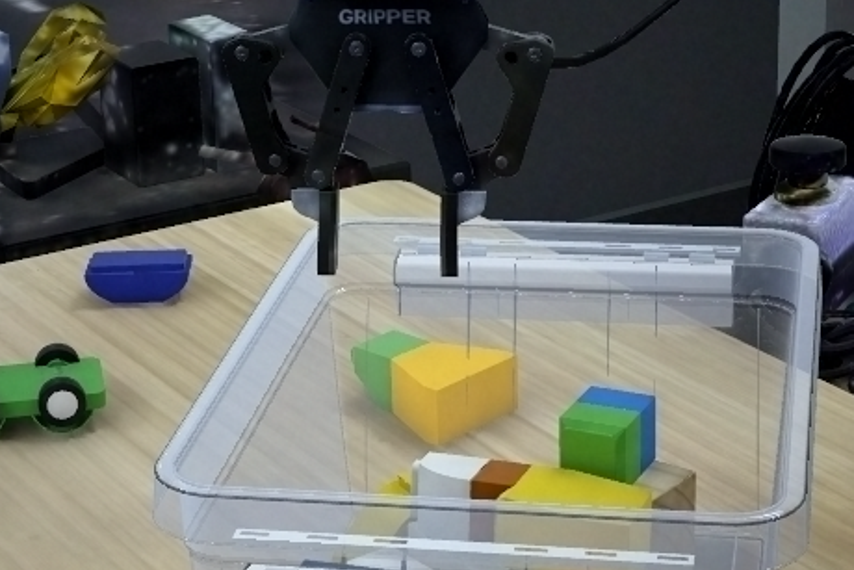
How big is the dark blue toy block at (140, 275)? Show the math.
Actual size ≈ 6.4 cm
Edge pixels: (84, 275), (188, 275)
Size in pixels = 188 - 84 = 104 px
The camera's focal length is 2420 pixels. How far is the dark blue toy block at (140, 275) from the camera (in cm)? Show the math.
Depth = focal length * actual size / size in pixels = 2420 * 6.4 / 104 = 148.9 cm
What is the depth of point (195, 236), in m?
1.600
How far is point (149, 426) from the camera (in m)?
1.312
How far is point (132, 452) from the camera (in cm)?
128.1
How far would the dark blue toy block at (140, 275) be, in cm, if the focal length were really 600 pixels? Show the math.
Depth = focal length * actual size / size in pixels = 600 * 6.4 / 104 = 36.9 cm
